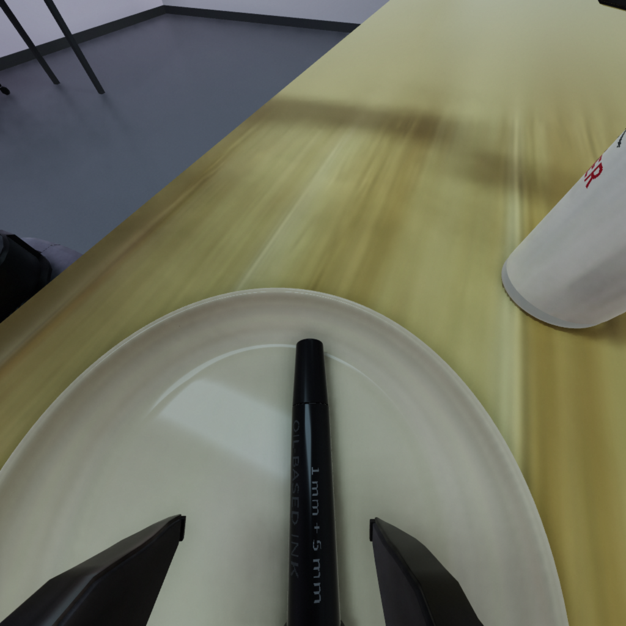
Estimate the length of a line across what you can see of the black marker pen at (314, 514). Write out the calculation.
Physical size ≈ 1.6 cm
Edges: (289, 514), (334, 514)
Apparent size = 334 − 289 = 45 px
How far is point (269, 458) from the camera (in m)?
0.110
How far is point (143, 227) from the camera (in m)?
0.195
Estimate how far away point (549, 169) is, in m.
0.226
